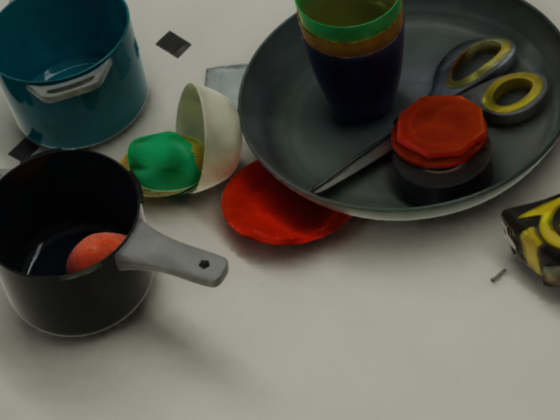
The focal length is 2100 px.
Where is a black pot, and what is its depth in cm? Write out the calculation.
Location: (78, 186)
Edges: (61, 149), (126, 317)
Size in pixels = √((126 - 61)² + (317 - 149)²) = 180 px
Physical size ≈ 12.8 cm
Distance = focal length × physical size / size in pixels = 2100 × 12.8 / 180 = 149.3 cm
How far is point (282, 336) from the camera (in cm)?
145.5
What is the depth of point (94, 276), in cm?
142.8
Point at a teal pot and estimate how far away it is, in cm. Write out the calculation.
Location: (57, 95)
Edges: (0, 89), (132, 25)
Size in pixels = √((132 - 0)² + (89 - 25)²) = 147 px
Physical size ≈ 11.1 cm
Distance = focal length × physical size / size in pixels = 2100 × 11.1 / 147 = 158.6 cm
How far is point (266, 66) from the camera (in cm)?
159.6
